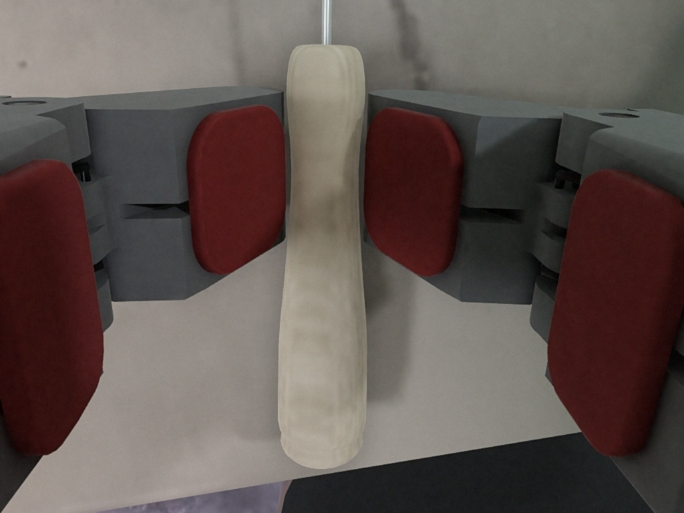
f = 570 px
Less than 20 cm between the lens and the spot at pixel (123, 159)? (Y/N) Answer: Y
Distance between the spot at pixel (282, 174) and the awl @ (331, 133) please
In centimetres, please. Leave out the unit. Answer: 1.4
Is the spot at pixel (429, 234) located more distant from the camera compared to the spot at pixel (391, 493)? (Y/N) Answer: N
between the spot at pixel (673, 310) and the awl @ (331, 133) which is further from camera Answer: awl @ (331, 133)
